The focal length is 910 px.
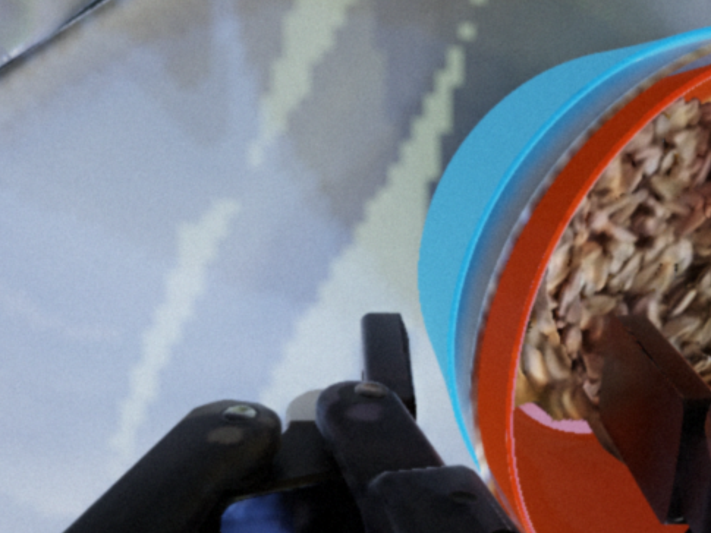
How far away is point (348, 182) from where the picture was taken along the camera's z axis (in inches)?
8.36

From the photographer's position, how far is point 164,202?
20.2cm

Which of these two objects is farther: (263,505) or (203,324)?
(203,324)

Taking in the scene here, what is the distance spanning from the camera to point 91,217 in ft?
0.65

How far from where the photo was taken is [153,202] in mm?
201

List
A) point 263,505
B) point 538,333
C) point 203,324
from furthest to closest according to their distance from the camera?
1. point 203,324
2. point 538,333
3. point 263,505

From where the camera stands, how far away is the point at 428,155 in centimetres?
21.6

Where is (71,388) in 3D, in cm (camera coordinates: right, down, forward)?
(-6.5, 2.8, 20.9)

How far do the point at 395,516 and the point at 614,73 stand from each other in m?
0.11

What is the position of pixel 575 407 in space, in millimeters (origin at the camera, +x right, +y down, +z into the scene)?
(49, 31, 200)

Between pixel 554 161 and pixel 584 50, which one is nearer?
pixel 554 161

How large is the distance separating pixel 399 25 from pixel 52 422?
12.1cm

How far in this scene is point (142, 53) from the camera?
192 mm

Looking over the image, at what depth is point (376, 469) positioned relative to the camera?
10.8 centimetres

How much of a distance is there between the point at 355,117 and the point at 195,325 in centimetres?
6.1

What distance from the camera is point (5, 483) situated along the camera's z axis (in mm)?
212
